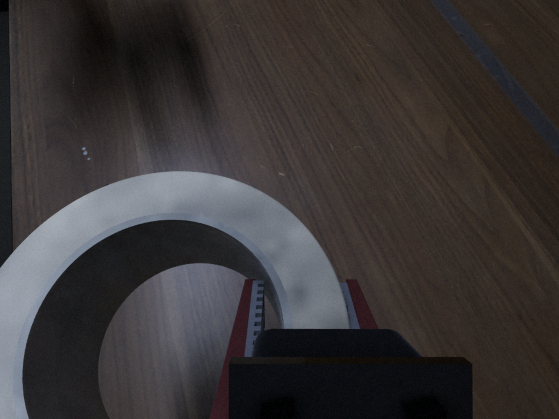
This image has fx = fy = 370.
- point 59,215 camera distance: 0.13 metres
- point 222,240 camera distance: 0.14 metres
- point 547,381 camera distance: 0.25 metres
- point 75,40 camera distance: 0.40 metres
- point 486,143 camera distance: 0.33 metres
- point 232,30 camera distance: 0.40 metres
